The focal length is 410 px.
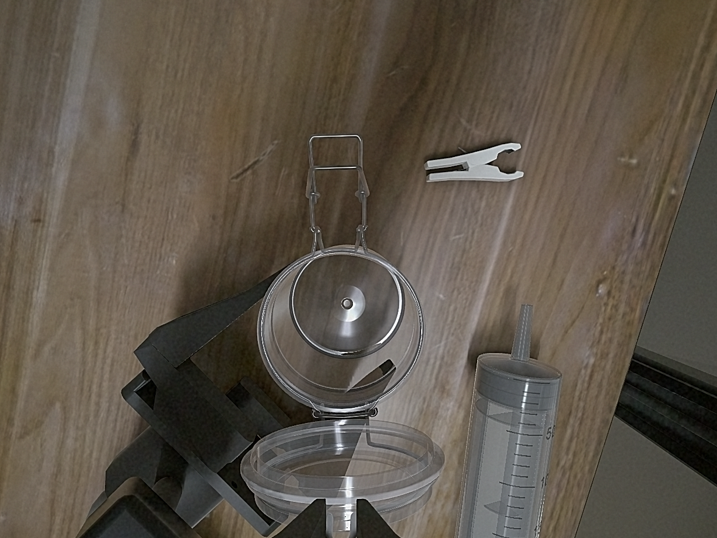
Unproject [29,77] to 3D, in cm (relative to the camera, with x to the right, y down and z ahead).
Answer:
(-20.7, -12.0, 25.6)

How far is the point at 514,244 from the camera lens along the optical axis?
27.2 cm

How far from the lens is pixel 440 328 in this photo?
27.6 cm

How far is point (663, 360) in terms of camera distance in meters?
0.62

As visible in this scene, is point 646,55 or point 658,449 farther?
point 658,449

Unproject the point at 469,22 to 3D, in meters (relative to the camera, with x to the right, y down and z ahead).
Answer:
(0.070, -0.154, 0.259)

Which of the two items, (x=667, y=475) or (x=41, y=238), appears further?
(x=667, y=475)

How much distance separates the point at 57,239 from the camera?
0.27 m

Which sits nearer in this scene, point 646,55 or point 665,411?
point 646,55

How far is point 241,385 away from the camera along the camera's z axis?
0.24 metres

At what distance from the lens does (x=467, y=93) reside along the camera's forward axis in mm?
262

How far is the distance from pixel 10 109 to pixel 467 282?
31.2 cm

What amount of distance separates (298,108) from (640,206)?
230 millimetres

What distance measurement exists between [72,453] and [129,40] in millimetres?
274

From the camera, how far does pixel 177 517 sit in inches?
6.07

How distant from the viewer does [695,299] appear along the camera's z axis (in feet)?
3.84

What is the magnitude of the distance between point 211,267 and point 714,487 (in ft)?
5.30
